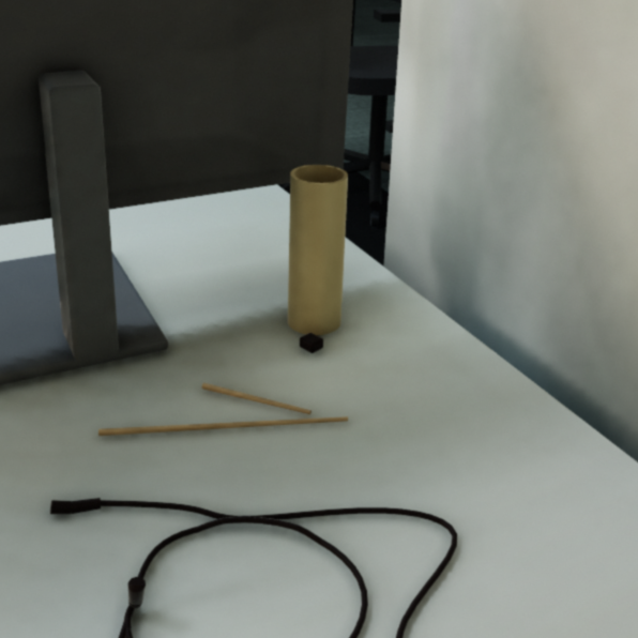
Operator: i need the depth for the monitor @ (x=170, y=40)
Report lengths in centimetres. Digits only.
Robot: 64.2
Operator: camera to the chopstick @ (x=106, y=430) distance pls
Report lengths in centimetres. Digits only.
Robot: 60.8
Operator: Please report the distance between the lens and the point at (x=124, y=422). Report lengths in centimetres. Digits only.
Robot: 62.5
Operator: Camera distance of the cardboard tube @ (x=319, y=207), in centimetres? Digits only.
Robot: 67.7
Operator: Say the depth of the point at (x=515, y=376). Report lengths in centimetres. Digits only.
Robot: 68.9
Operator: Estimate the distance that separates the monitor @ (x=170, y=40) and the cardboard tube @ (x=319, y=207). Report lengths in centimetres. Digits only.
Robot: 17.0
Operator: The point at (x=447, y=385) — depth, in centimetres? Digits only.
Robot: 67.5
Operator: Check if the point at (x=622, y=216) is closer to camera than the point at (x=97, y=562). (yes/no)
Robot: no
